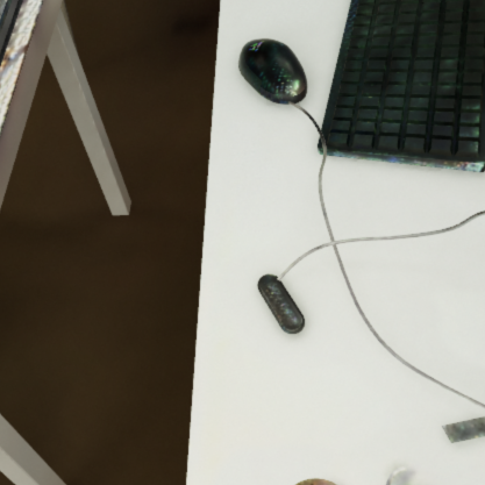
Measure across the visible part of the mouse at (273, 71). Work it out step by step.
Physical size ~ 6.1 cm
Edge pixels: (254, 89), (294, 53)
Size in the image = sqrt((294 - 254)**2 + (89 - 53)**2) = 54 px
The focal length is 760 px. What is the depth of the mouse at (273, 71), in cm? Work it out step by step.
Depth = focal length * physical size / size in the image = 760 * 6.1 / 54 = 85.9 cm
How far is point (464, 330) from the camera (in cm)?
66.9
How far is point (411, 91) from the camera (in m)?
0.829
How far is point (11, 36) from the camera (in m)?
0.983
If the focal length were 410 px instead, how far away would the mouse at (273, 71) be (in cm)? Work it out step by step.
Depth = focal length * physical size / size in the image = 410 * 6.1 / 54 = 46.3 cm
